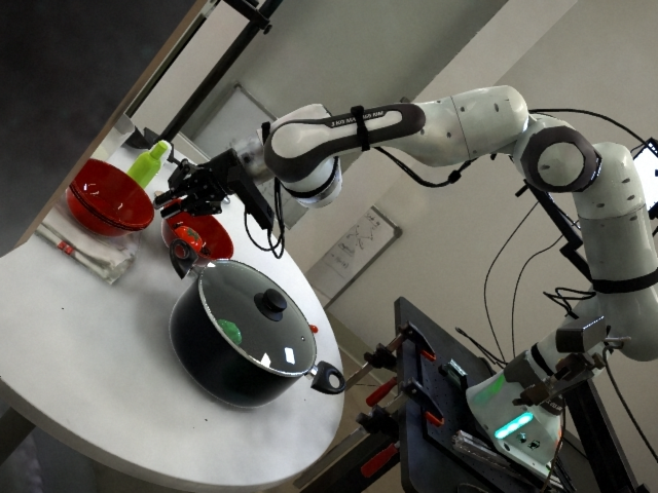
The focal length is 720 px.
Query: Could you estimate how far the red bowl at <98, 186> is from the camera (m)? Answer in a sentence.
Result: The z-distance from the camera to the red bowl at <98, 186> is 1.30 m.
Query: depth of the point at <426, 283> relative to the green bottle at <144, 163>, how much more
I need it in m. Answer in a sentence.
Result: The depth gap between the green bottle at <144, 163> and the farther point at <426, 283> is 1.64 m.
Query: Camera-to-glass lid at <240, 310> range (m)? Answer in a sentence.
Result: From the lens, the glass lid at <240, 310> is about 1.14 m away.
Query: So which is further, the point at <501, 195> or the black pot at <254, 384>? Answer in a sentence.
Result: Out of the point at <501, 195> and the black pot at <254, 384>, the one further from the camera is the point at <501, 195>.
